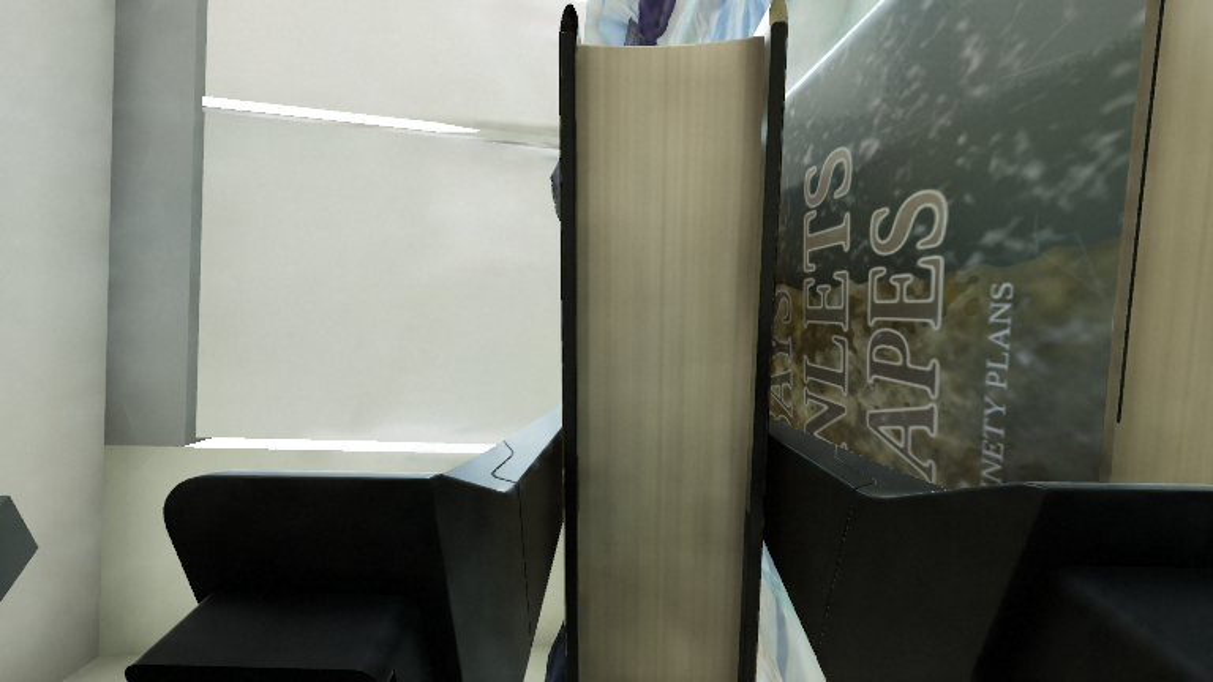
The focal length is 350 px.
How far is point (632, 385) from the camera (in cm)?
7.7
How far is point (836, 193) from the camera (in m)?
0.113
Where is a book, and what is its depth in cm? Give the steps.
Pixel: (709, 196)
Edge pixels: (561, 341), (772, 341)
Size in pixels = 772 - 561 = 211 px
Actual size ~ 4.4 cm
Depth = focal length * actual size / size in pixels = 350 * 4.4 / 211 = 7.3 cm
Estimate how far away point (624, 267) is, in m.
0.074
